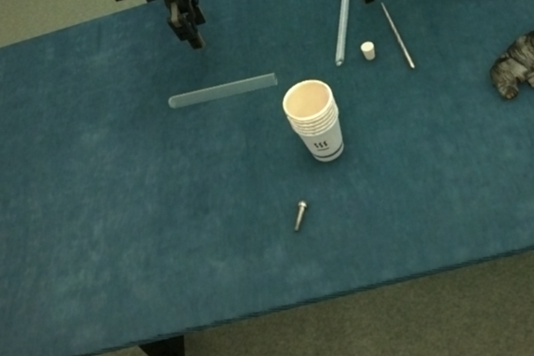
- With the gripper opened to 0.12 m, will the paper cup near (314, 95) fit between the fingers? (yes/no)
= yes
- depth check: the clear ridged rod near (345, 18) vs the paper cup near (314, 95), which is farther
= clear ridged rod
